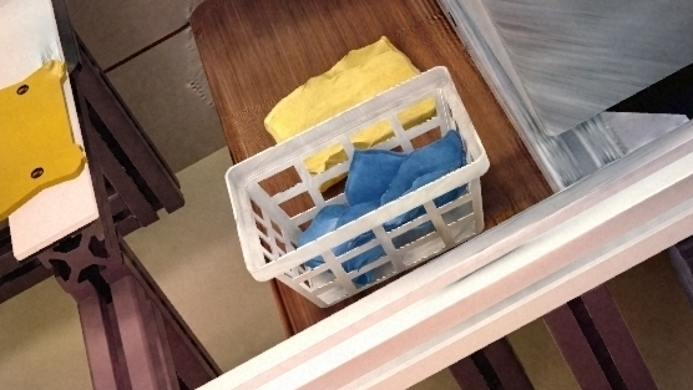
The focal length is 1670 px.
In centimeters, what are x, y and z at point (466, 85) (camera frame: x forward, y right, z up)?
(106.9, 7.7, 7.0)

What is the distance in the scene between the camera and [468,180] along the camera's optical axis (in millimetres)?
914

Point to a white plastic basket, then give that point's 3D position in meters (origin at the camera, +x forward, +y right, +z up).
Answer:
(365, 115), at (0.994, 0.011, 0.047)

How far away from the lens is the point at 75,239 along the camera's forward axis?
100.4 cm

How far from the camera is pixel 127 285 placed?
1.011m

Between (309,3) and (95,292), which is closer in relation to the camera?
(95,292)

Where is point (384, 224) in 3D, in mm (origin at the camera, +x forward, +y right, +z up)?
(936, 21, -17)

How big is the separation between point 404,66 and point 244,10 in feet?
0.640

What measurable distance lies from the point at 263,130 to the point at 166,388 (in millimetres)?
241

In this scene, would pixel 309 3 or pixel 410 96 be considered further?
pixel 309 3

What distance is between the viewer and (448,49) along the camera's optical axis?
1.105 meters

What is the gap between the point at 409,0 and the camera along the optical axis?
116.5 cm

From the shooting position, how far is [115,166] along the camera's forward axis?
4.264ft

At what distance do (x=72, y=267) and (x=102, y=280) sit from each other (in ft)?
0.103

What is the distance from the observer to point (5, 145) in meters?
1.061

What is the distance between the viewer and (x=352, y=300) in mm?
971

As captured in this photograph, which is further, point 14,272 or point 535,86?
point 14,272

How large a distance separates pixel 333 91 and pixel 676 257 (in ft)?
0.903
